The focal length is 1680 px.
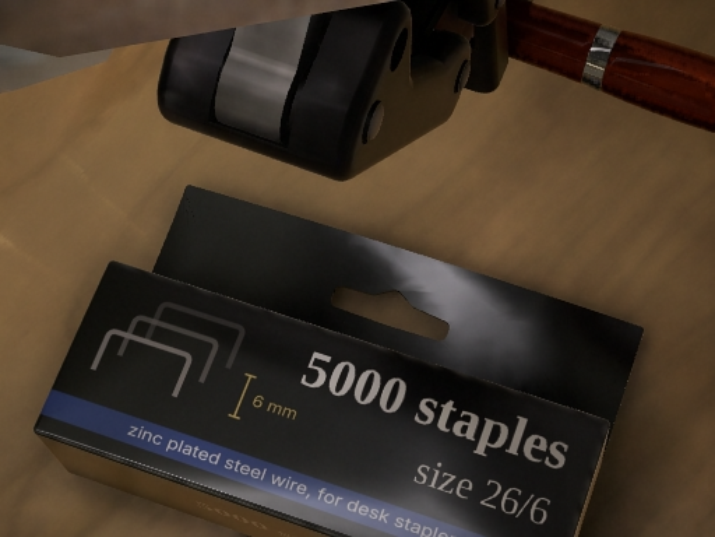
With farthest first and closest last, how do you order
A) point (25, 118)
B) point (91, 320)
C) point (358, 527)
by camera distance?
point (25, 118)
point (91, 320)
point (358, 527)

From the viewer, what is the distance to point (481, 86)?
30.5cm

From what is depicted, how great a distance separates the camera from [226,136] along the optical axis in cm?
21.4

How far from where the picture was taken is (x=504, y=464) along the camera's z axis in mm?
327

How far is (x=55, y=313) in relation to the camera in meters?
0.380

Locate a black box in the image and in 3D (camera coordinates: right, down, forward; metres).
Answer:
[145, 404], at (-0.042, 0.027, 0.336)

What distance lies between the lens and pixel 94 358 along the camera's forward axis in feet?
1.120

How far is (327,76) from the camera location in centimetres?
20.8

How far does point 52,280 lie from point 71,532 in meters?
0.059

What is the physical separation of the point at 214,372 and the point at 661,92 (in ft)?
0.347

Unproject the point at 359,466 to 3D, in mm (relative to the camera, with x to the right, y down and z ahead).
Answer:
(0, 39, 328)

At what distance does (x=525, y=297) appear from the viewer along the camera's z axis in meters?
0.370

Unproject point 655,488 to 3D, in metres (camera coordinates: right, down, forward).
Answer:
(0.063, 0.046, 0.355)

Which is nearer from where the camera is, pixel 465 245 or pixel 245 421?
pixel 245 421

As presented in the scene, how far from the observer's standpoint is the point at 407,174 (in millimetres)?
387

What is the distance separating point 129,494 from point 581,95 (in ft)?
0.453

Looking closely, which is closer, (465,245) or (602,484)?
(602,484)

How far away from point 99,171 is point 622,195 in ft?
0.397
